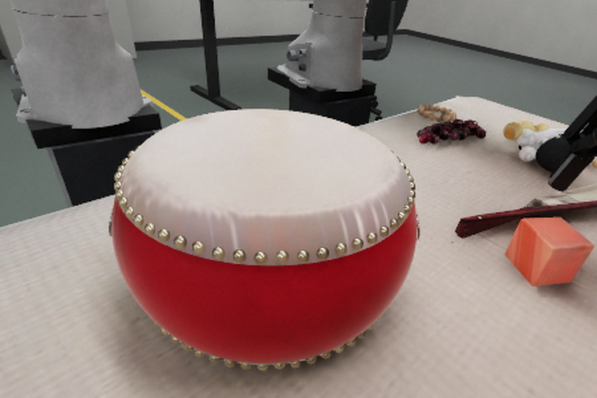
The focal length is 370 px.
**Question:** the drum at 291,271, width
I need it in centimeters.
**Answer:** 20.0 cm

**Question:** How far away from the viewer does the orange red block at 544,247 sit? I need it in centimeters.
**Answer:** 36.2 cm

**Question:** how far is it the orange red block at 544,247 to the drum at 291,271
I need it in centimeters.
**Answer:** 27.7 cm

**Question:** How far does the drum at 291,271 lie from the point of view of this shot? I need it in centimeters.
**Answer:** 20.8 cm

